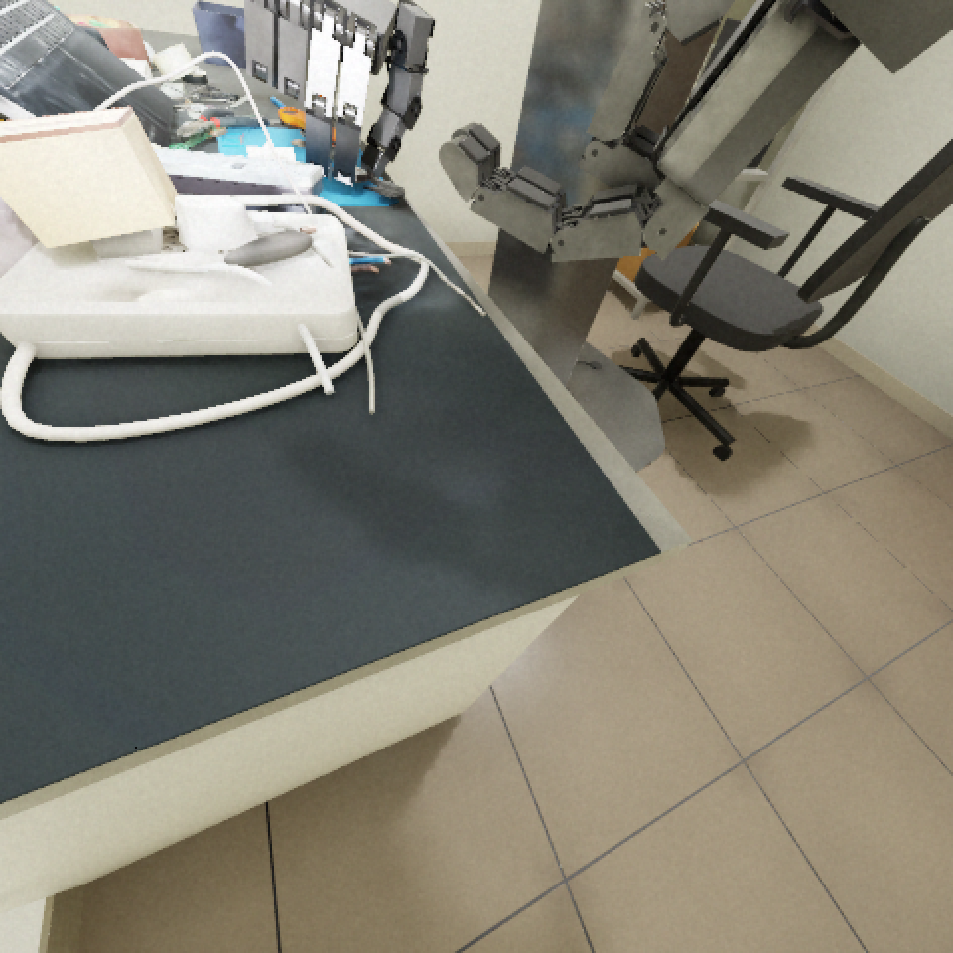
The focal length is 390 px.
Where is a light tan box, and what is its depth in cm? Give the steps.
Pixel: (90, 157)
Endpoints: (55, 115), (78, 242)
Size in the image = √((78 − 55)² + (242 − 115)²) = 129 px
Real size ≈ 8.2 cm
Depth = focal length × real size ÷ size in the image = 390 × 8.2 ÷ 129 = 24.8 cm
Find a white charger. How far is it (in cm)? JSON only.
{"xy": [219, 233], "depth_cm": 28.9}
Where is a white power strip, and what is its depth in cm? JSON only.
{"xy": [78, 318], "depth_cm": 24.3}
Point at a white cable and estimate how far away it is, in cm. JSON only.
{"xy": [10, 411], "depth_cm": 22.3}
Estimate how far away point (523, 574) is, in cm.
21.4
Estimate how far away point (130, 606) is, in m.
0.178
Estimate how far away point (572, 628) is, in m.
0.952
